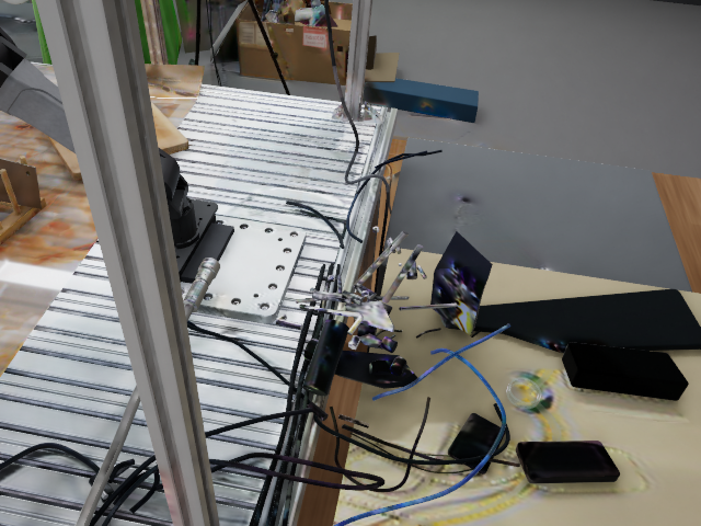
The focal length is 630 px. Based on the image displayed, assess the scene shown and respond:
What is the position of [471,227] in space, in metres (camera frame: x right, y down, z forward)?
(0.260, -0.077, 1.350)

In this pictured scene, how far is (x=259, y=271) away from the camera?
1008mm

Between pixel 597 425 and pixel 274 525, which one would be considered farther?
pixel 597 425

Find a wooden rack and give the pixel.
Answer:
(23,212)

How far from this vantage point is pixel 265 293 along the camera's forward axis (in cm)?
97.1

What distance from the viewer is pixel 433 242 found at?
51.32 inches

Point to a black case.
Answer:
(643, 376)

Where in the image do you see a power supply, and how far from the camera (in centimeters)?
(538,467), 79.7 centimeters

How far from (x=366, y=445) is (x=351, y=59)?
0.86 metres

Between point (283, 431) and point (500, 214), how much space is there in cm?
79.8

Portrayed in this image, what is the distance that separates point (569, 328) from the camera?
3.261 feet

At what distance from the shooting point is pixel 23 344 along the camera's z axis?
0.89 meters

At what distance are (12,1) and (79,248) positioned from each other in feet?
6.15

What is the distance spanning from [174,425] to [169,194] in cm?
53.0

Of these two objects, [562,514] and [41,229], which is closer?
[562,514]

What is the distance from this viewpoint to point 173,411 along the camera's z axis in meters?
0.44

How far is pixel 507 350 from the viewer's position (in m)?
0.97

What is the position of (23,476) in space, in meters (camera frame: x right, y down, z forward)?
(-0.386, 0.251, 0.741)

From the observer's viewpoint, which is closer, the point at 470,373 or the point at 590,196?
the point at 470,373

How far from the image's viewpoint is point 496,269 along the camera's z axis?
43.81 inches

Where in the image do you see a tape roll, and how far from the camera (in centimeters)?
(516, 400), 88.3 centimeters
